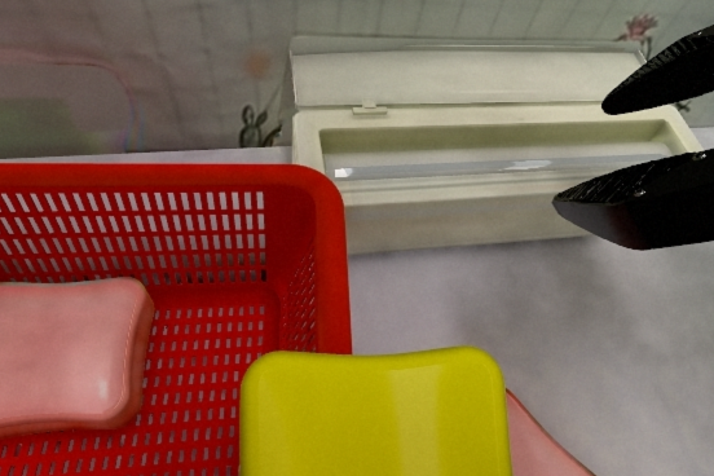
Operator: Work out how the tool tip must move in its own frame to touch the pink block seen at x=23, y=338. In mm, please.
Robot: 205 millimetres to the left; 8 millimetres up; 103 millimetres forward.
